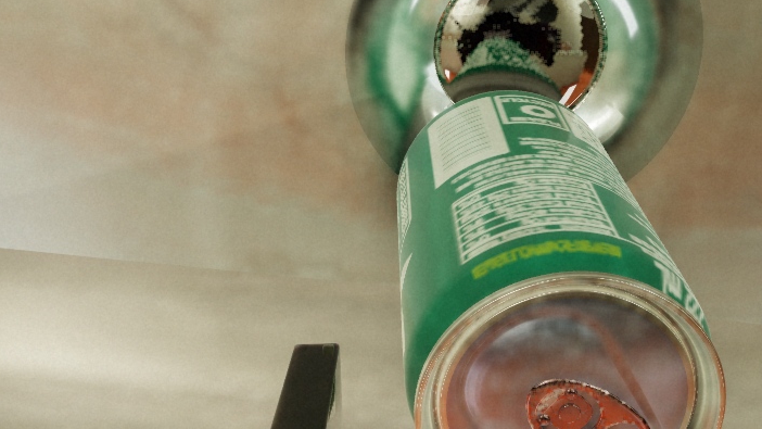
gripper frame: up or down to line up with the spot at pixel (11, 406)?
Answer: Down.
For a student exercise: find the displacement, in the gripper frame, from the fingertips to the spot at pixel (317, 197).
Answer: 2.1 inches left, 0.1 inches up, 3.8 inches forward.
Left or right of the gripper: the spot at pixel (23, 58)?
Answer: Left.
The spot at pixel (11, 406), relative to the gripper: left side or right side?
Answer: Left.
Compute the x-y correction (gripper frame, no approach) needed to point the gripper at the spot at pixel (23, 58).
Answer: 5.0 inches left, 1.7 inches up.
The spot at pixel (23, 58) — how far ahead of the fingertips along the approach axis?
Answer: 3.4 inches.
